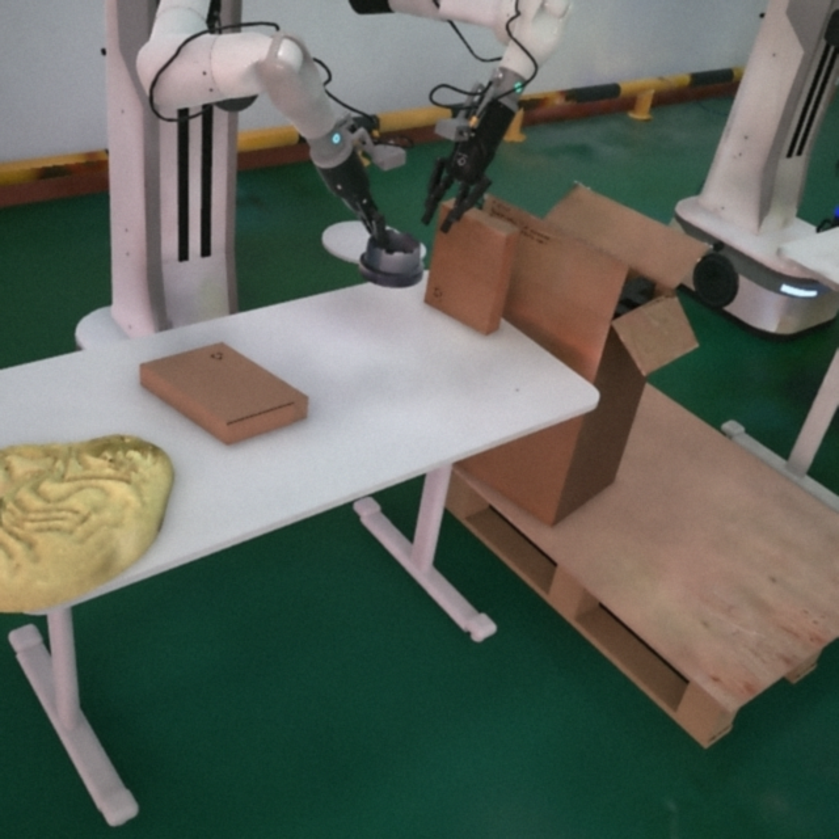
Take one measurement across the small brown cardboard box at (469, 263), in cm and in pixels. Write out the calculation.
Physical size ≈ 24.7 cm
Opposite edges: (457, 320), (482, 211)
Size in the image = √((482 − 457)² + (320 − 211)²) = 112 px
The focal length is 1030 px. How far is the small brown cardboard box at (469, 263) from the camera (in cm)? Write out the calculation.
Distance from the camera = focal length × physical size / size in the image = 1030 × 24.7 / 112 = 227.2 cm
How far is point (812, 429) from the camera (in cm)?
301.4
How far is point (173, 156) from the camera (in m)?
2.348
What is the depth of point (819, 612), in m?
2.449
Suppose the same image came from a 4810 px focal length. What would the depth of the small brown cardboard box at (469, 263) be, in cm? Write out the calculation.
Distance from the camera = focal length × physical size / size in the image = 4810 × 24.7 / 112 = 1060.8 cm
